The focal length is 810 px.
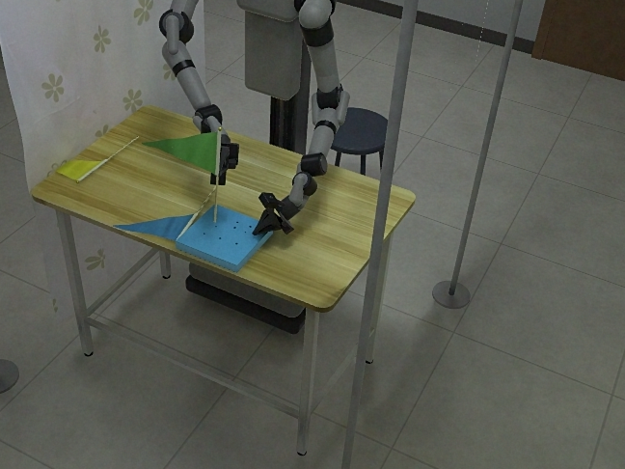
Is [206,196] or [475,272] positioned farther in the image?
[475,272]

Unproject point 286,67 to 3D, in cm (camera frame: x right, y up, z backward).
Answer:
(-7.9, 51.5, -251.0)

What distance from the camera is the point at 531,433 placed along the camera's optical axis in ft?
9.02

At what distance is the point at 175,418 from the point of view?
106.94 inches

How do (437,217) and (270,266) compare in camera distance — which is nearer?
(270,266)

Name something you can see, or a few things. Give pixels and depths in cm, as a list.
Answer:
- blue flag (164, 230): 230.9 cm
- green flag (206, 157): 206.8 cm
- yellow flag (74, 172): 249.3 cm
- blue block (236, 236): 226.6 cm

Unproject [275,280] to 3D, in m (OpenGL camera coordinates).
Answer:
(-0.100, -0.123, -2.180)

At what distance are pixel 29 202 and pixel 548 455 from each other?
2357 mm

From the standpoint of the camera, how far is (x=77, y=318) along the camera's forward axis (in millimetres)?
2783

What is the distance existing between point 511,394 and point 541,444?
0.714ft

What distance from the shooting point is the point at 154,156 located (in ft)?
8.48

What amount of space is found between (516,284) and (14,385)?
6.401 ft

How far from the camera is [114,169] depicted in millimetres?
2522

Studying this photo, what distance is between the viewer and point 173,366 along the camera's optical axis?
2.89 meters

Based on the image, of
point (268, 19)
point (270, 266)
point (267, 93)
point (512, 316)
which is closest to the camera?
point (270, 266)

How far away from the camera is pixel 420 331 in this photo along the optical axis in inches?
121.39

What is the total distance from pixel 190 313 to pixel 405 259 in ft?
3.04

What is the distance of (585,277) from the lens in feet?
11.06
